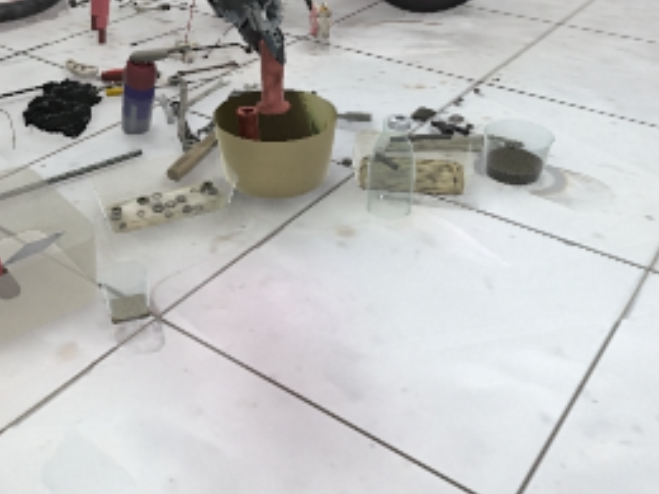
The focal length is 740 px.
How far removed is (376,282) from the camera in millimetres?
817

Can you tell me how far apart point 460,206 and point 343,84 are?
0.417 meters

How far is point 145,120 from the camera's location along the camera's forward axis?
1087 millimetres

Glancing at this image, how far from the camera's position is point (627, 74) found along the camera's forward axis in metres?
1.318

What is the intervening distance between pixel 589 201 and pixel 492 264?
0.673 ft

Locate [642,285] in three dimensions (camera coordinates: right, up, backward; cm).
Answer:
(34.1, -4.1, -82.4)

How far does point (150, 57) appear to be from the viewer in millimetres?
1014

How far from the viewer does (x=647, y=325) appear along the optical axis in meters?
0.769

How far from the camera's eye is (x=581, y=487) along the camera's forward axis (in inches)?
23.91

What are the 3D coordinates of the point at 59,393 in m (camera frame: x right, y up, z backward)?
(-0.249, -0.135, -0.672)

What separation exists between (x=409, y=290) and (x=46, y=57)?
0.926 metres

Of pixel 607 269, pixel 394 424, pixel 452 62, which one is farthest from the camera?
pixel 452 62

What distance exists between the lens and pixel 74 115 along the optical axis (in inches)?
44.49

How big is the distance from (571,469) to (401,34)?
1.059 metres

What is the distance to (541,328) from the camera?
76.2 cm

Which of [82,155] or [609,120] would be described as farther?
[609,120]
